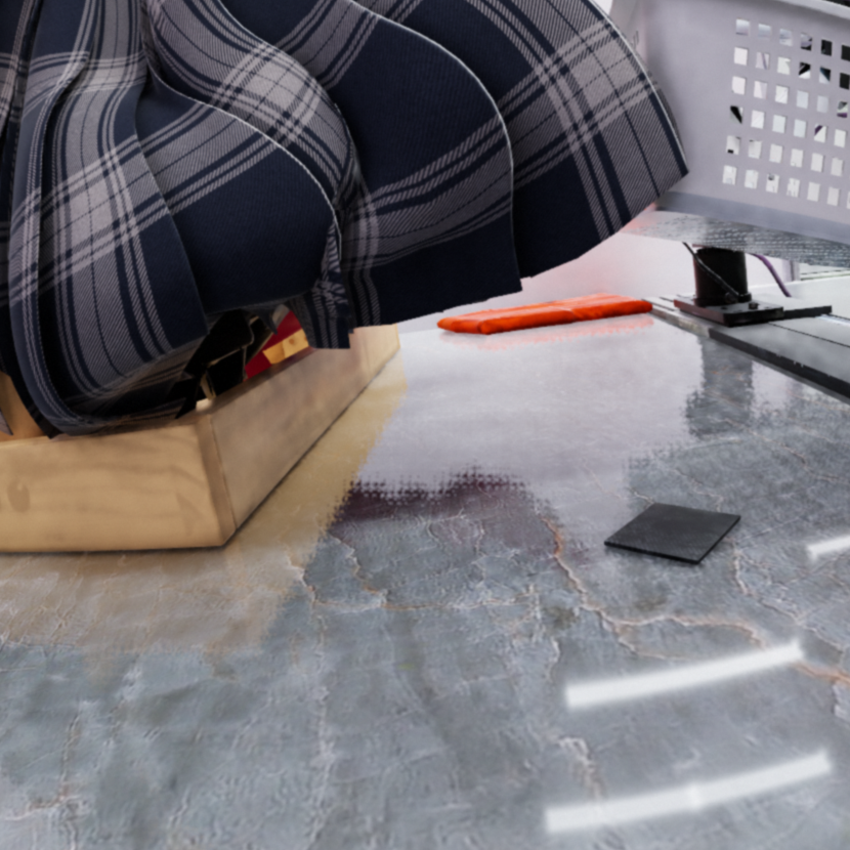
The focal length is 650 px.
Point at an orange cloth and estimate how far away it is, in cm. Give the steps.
Location: (501, 316)
Edges: (443, 328), (641, 300)
Size in pixels = sqrt((641 - 443)**2 + (328 - 300)**2) = 200 px
Real size ~ 27.2 cm
Distance = focal length * real size / size in pixels = 650 * 27.2 / 200 = 88.4 cm
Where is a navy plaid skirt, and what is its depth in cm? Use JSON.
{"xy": [494, 85], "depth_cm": 21.6}
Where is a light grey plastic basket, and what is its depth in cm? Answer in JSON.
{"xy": [700, 18], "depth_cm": 24.2}
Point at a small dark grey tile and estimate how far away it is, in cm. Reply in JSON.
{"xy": [691, 533], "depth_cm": 21.0}
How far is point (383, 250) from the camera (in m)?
0.230
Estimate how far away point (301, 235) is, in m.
0.210
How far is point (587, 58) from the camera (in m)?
0.225
